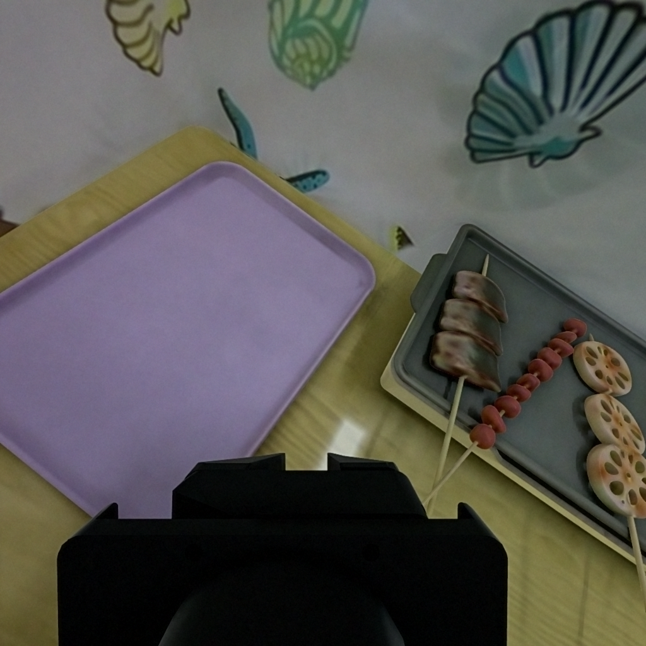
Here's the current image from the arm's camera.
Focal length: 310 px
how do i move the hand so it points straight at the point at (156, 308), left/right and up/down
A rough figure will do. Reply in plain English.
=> That's 0.13 meters to the left and 0.09 meters up.
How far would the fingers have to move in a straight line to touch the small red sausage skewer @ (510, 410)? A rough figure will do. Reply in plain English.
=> roughly 0.16 meters
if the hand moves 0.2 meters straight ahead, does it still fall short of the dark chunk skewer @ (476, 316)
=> No
